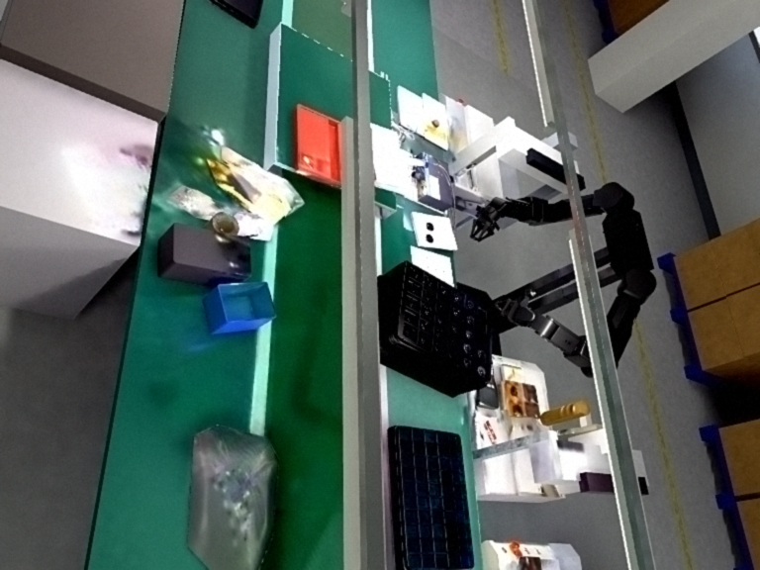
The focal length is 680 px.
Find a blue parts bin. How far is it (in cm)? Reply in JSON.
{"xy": [255, 313], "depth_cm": 222.1}
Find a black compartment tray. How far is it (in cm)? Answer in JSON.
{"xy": [481, 318], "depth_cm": 266.2}
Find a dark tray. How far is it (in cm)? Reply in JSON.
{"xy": [449, 540], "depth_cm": 233.5}
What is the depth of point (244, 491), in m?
1.953
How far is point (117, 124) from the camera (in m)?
2.174
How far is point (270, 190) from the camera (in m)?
2.449
